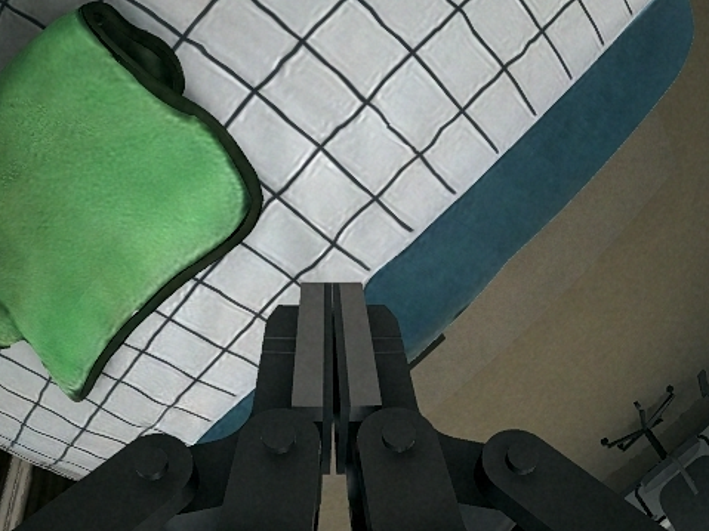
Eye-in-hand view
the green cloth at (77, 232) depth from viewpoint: 8 inches
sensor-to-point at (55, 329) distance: 9 inches
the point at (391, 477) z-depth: 2 inches
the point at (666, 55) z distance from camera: 10 inches
